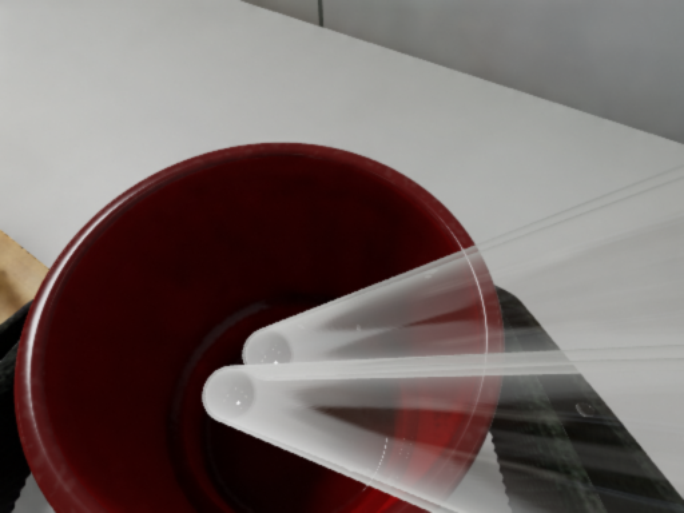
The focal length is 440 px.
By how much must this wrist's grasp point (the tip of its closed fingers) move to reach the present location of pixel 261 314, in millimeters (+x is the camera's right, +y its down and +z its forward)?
(-14, 11, 49)

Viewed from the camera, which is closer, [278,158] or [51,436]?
[51,436]

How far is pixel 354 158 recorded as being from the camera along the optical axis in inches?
3.78

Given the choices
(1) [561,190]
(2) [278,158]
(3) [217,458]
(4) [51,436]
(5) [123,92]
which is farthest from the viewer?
(5) [123,92]

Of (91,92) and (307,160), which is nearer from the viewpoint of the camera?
(307,160)

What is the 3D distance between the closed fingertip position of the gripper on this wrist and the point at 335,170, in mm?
30

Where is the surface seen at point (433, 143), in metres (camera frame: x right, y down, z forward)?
(0.052, -0.065, 0.252)

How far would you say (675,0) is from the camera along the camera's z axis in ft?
0.69

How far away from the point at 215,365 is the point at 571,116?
0.25 metres

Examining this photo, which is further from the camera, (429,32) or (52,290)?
(429,32)

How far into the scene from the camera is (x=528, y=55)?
0.876ft

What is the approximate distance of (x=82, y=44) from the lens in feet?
1.01

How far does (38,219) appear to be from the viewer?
22.2 centimetres

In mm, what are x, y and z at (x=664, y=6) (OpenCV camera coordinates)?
(158, -123, 215)

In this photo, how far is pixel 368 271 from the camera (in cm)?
12.5

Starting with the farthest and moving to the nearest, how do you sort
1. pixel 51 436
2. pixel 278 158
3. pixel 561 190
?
pixel 561 190 > pixel 278 158 > pixel 51 436

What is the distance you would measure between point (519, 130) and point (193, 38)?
232 mm

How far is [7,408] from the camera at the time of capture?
0.07 meters

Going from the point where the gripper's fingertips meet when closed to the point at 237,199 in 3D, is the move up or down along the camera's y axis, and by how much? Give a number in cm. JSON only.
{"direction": "up", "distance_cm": 2.2}

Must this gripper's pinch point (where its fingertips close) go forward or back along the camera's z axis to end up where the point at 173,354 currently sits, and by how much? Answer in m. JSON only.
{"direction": "forward", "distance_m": 0.028}

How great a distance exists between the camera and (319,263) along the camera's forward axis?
132 mm

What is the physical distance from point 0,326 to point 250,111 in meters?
0.21

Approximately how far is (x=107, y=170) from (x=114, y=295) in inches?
6.96

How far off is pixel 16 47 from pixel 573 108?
0.38 metres

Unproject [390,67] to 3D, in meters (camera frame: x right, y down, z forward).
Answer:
(0.032, -0.126, 0.293)

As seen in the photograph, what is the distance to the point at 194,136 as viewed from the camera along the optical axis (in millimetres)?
256

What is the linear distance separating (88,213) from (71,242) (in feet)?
0.54
